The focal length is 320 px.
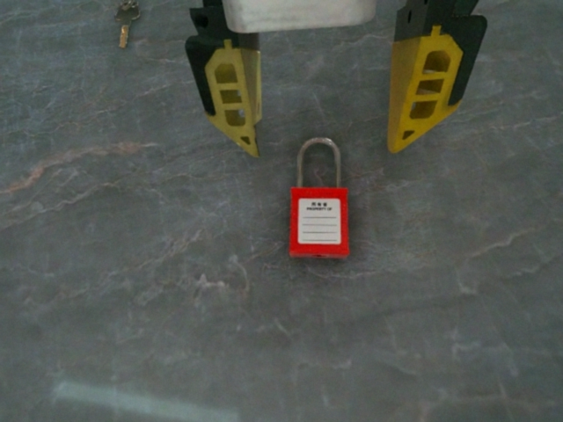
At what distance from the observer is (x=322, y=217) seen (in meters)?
0.207

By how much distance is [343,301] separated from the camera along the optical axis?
0.694ft

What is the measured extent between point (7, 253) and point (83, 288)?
6.8 cm

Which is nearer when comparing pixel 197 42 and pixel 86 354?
pixel 197 42

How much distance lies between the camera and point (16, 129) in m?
0.264

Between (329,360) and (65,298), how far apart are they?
0.613 ft

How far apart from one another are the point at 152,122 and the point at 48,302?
15.2 centimetres

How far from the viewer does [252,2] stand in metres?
0.082

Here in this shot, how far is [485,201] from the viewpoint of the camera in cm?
22.3

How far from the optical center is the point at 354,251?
0.220 m

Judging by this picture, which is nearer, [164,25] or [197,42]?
[197,42]

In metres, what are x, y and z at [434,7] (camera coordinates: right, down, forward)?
(0.061, -0.081, 0.127)

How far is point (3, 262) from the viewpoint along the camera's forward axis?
0.234 meters

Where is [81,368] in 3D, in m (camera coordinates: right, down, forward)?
(-0.133, 0.105, 0.211)

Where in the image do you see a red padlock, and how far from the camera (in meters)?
(329,229), 0.204 meters

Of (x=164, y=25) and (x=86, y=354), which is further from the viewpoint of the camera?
(x=164, y=25)

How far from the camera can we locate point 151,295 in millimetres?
221

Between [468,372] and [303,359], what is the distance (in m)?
0.101
